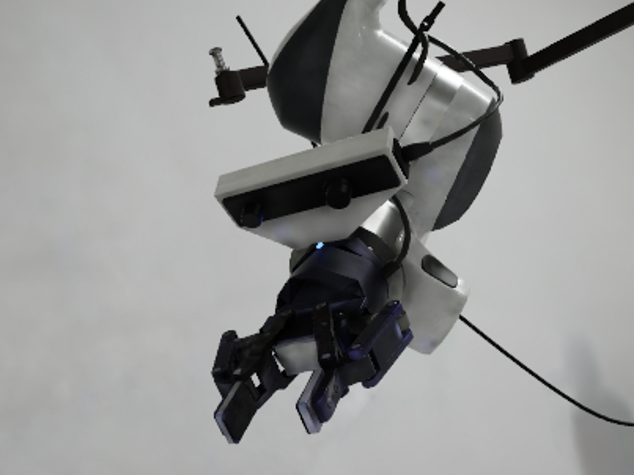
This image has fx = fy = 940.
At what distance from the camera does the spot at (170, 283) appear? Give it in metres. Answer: 1.83
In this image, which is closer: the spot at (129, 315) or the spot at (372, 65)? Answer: spot at (372, 65)
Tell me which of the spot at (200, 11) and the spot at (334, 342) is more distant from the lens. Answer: spot at (200, 11)
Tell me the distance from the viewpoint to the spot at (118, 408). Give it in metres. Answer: 1.69
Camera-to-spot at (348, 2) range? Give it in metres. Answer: 0.69
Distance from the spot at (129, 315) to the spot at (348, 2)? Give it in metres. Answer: 1.18
